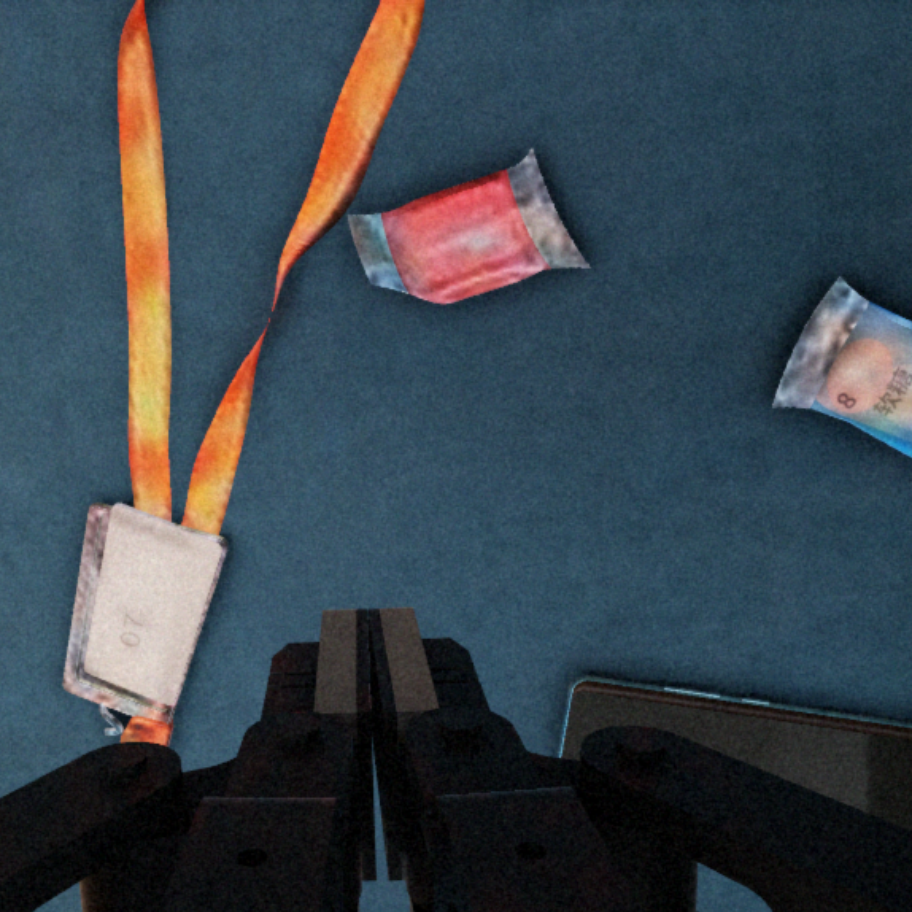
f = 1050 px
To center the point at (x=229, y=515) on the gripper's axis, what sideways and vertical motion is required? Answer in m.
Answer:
0.048 m to the left / 0.049 m down.
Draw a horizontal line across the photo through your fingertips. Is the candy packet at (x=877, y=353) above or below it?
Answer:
Above.
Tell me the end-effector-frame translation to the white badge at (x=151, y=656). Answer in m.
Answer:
0.084 m to the left / 0.116 m down / 0.278 m forward.
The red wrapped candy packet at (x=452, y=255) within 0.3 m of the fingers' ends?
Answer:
Yes.
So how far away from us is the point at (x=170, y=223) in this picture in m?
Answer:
0.383 m.
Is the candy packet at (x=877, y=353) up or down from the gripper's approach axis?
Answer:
Up.
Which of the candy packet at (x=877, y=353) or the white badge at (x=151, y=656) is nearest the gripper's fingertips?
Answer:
The candy packet.
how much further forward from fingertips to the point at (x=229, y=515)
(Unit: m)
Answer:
0.266 m.
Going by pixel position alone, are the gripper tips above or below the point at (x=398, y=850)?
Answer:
Above.
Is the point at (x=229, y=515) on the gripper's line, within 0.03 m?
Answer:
No.
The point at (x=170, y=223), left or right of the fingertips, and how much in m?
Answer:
0.066 m to the left.
